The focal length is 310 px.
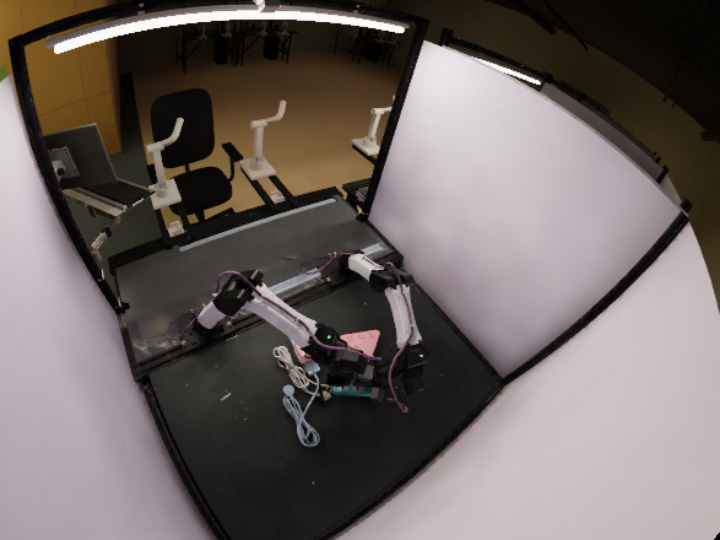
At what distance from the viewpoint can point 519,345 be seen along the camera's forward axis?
1.08m

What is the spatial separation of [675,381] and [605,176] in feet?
2.13

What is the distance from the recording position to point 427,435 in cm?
93.4

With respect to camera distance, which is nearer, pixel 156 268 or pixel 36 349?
pixel 36 349

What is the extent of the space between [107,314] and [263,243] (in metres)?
0.72

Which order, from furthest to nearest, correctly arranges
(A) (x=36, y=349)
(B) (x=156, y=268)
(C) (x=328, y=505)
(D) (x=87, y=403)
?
1. (B) (x=156, y=268)
2. (C) (x=328, y=505)
3. (D) (x=87, y=403)
4. (A) (x=36, y=349)

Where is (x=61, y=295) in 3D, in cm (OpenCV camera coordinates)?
(-67.6, 5.9, 47.0)

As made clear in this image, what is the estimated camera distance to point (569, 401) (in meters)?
0.47

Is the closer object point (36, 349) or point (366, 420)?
point (36, 349)

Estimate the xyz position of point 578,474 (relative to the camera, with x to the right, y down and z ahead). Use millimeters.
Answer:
(265, 247, 251)

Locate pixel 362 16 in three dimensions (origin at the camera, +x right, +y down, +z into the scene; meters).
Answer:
(0.010, -0.760, 0.714)

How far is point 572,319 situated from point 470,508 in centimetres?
74.3

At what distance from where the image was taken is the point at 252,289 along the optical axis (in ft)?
2.24

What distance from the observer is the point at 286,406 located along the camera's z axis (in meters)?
0.88

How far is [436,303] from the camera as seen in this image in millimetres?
1377

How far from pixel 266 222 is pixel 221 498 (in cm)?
115.5

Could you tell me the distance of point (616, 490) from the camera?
0.557ft

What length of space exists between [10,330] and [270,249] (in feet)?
3.59

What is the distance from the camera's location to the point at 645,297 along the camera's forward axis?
1.599 feet

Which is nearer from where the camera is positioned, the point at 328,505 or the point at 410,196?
the point at 328,505

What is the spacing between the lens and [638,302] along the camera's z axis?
0.51 metres

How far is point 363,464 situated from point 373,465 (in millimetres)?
32

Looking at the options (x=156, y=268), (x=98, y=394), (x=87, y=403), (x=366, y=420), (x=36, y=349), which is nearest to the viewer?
(x=36, y=349)
